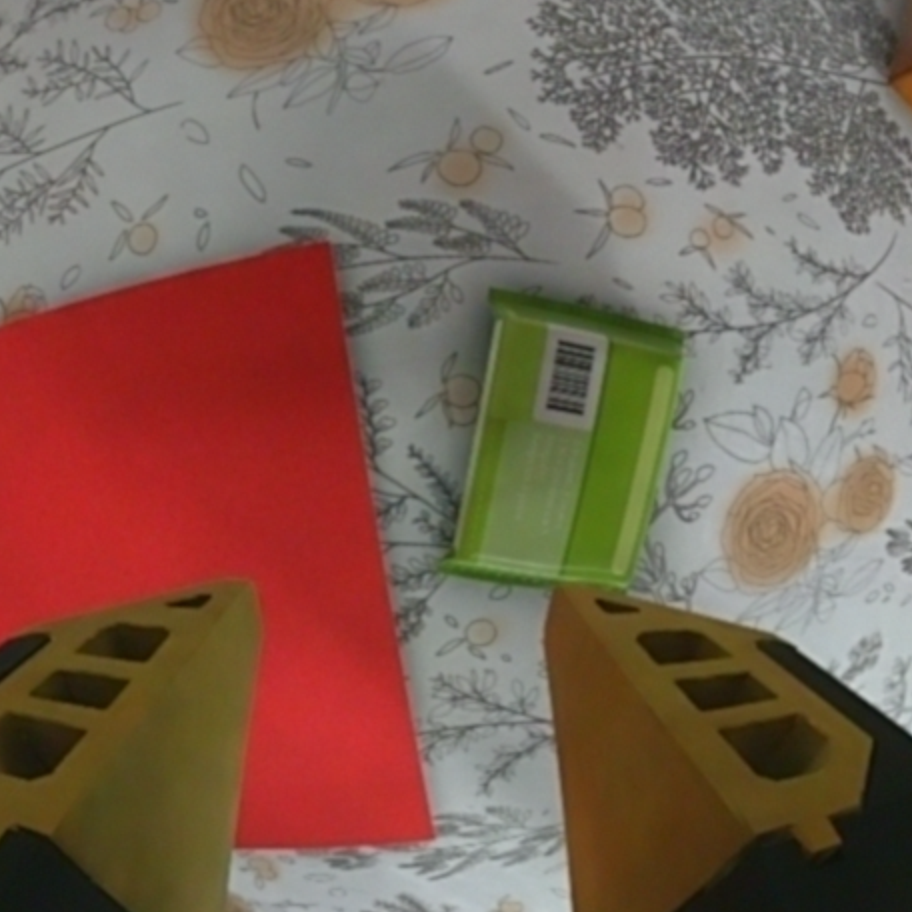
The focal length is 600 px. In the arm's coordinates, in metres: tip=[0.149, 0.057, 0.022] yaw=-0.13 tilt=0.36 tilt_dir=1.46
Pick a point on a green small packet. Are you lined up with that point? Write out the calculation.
Green small packet: pixel (577, 463)
Where the gripper would land: (409, 503)
Offset right in the image ≈ 0.040 m
Offset up in the image ≈ 0.015 m
Image right, in the arm's axes = (cos(yaw), sin(yaw)) = (cos(-0.13), sin(-0.13)) = (0.992, -0.130)
Image up, in the arm's axes = (-sin(yaw), cos(yaw)) = (0.130, 0.992)
Move = offset right · image right + offset up · image up = 0.040 · (0.992, -0.130) + 0.015 · (0.130, 0.992) = (0.042, 0.010) m
New position = tip + move = (0.149, 0.057) + (0.042, 0.010) = (0.191, 0.067) m
Distance to move = √(0.042² + 0.010²) = 0.043 m
Lined up (within 0.02 m)? 0.043 ≥ 0.02, so no
